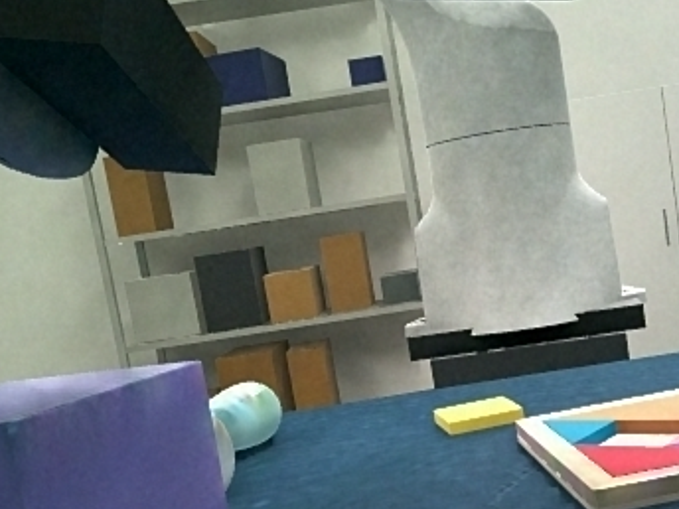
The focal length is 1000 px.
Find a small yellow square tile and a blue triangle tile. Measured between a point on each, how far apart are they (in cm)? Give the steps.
Small yellow square tile: pixel (506, 409), depth ≈ 46.2 cm
Blue triangle tile: pixel (595, 435), depth ≈ 38.1 cm
Offset across the image ≈ 3.1 cm
Depth offset = 46.2 - 38.1 = 8.1 cm
Straight-line distance = √(offset across the image² + depth offset²) = √(3.1² + 8.1²) = 8.7 cm
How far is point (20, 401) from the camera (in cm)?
24.7
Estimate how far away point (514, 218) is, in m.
0.710
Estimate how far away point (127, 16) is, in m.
0.201
